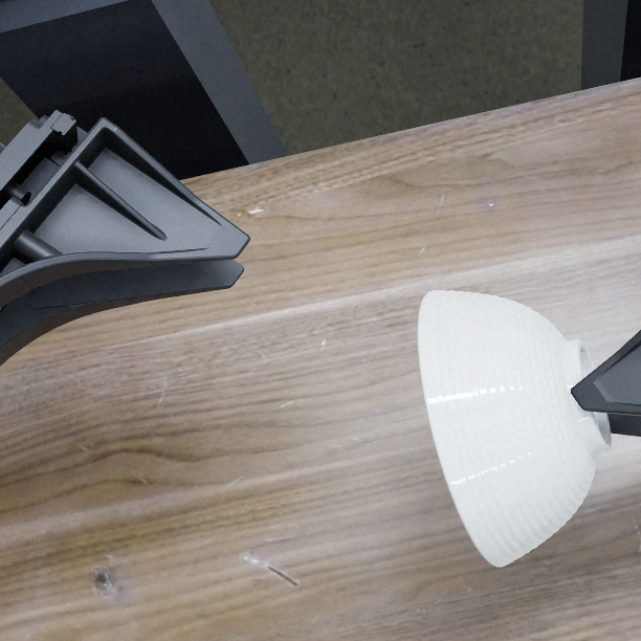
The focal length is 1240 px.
Q1. How far is the white bowl at (x=506, y=371) from me, looking through this camera in inches?
A1. approx. 22.1 inches

Q2. need distance the spot at (x=224, y=608) to the spot at (x=428, y=206)
Answer in inches.
A2. approx. 11.4 inches

Q3. How much more distant from the viewpoint is the spot at (x=4, y=622) than the spot at (x=191, y=283) in inches?
A3. approx. 9.0 inches

Q4. I want to know how far the spot at (x=223, y=575) is from the camera. Answer in inches.
A4. approx. 30.6 inches

Q5. So which is further, the spot at (x=224, y=608) or the spot at (x=523, y=309)?
A5. the spot at (x=224, y=608)

